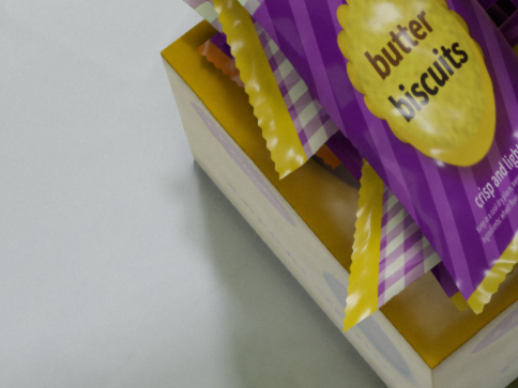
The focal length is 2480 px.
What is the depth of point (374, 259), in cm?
90.7
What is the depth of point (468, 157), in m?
0.894
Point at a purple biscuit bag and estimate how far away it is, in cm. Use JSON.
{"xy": [454, 87], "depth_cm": 90.0}
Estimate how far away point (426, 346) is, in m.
0.946
